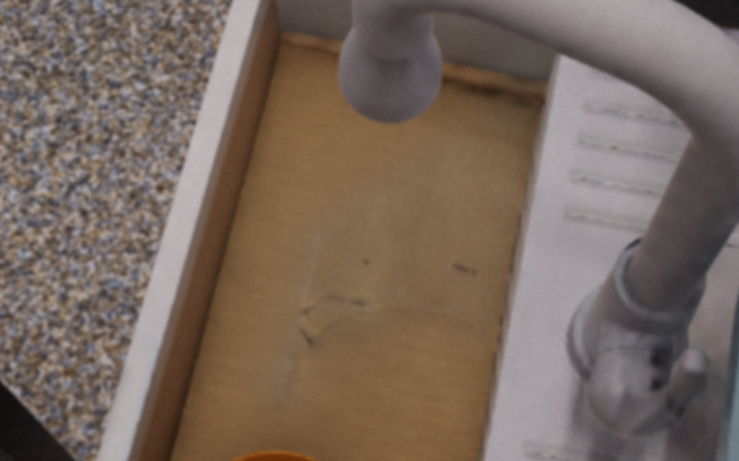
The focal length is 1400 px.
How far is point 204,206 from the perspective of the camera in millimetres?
643

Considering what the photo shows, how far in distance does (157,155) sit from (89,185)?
0.06 metres

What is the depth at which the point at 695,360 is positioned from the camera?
0.49 metres

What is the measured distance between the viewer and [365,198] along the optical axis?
72.4 centimetres

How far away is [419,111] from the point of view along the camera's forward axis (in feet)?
1.56

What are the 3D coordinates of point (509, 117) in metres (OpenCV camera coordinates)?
(0.075, -0.060, 0.745)

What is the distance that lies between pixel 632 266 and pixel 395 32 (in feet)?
0.48

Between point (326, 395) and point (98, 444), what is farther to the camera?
point (98, 444)

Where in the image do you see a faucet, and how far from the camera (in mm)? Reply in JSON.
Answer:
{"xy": [679, 62], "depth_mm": 371}

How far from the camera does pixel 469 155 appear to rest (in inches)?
29.03

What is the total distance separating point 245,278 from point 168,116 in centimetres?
55.3

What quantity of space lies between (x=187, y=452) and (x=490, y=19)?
0.35m

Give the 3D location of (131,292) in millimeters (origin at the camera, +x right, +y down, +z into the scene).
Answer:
(-198, 52, 1169)

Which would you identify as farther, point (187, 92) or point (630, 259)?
point (187, 92)

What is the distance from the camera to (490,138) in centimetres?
74.2

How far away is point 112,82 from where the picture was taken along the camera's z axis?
4.080 ft

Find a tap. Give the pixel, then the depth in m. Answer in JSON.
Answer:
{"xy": [645, 392], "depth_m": 0.523}

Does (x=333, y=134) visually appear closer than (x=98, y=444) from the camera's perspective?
Yes

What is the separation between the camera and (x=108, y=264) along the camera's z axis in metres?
1.18
